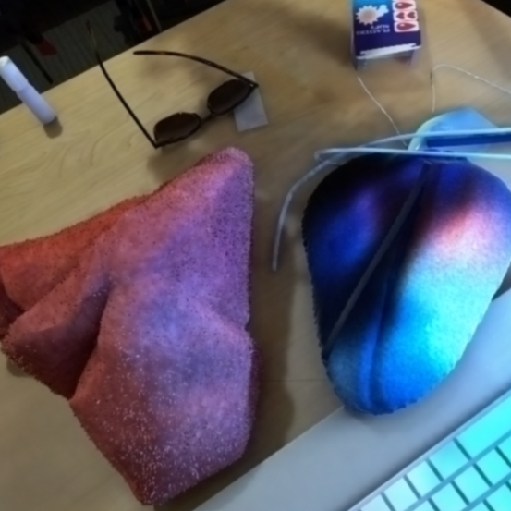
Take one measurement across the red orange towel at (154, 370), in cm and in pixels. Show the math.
Physical size ≈ 21.1 cm
Endpoints: (91, 218), (201, 481)
Apparent size = √((201 − 91)² + (481 − 218)²) = 285 px
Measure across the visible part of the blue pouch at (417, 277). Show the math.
Physical size ≈ 15.1 cm
Endpoints: (312, 293), (509, 264)
Apparent size = √((509 − 312)² + (293 − 264)²) = 199 px
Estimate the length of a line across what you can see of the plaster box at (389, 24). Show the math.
Physical size ≈ 7.4 cm
Endpoints: (352, 28), (418, 22)
Apparent size = √((418 − 352)² + (28 − 22)²) = 66 px
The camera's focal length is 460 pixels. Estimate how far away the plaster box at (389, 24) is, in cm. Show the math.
Distance from the camera = focal length × physical size ÷ apparent size = 460 × 7.4 ÷ 66 = 51.6 cm
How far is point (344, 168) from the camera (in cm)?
42.8
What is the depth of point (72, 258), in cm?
34.3
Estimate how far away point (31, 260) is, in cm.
35.0
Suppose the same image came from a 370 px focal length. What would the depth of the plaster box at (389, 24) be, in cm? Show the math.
Distance from the camera = focal length × physical size ÷ apparent size = 370 × 7.4 ÷ 66 = 41.5 cm
